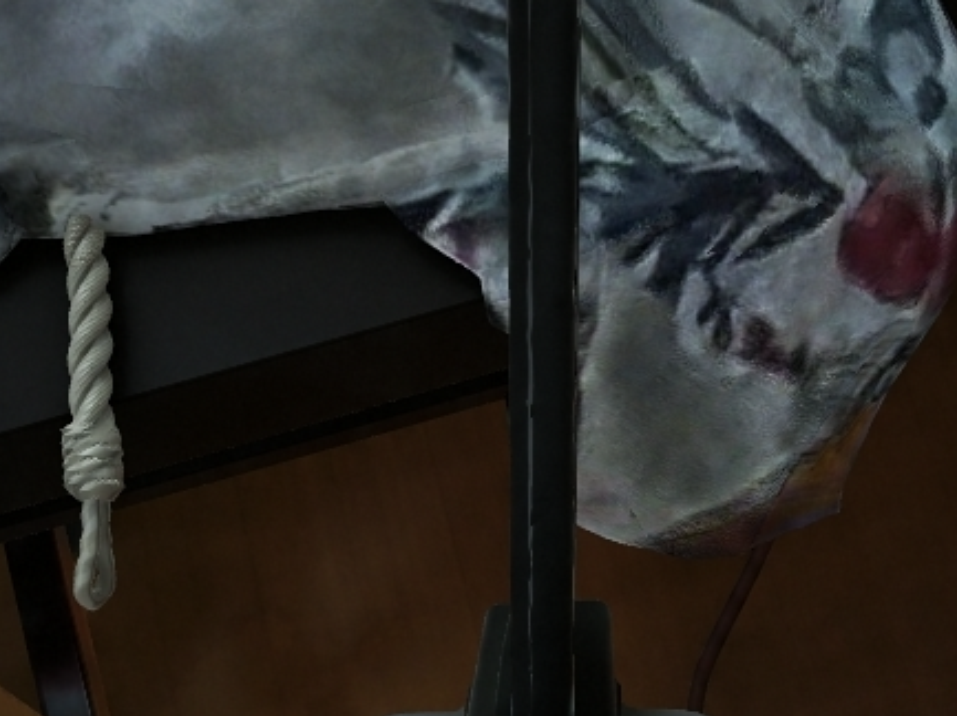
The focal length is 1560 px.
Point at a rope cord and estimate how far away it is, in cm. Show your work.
Pixel: (96, 445)
Opposite edges: (77, 214), (101, 605)
Size in pixels = √((101 − 77)² + (605 − 214)²) = 392 px
Real size ≈ 10.9 cm
Depth = focal length × real size ÷ size in pixels = 1560 × 10.9 ÷ 392 = 43.4 cm
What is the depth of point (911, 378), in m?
0.938
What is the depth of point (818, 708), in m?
0.870
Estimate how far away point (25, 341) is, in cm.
43.7
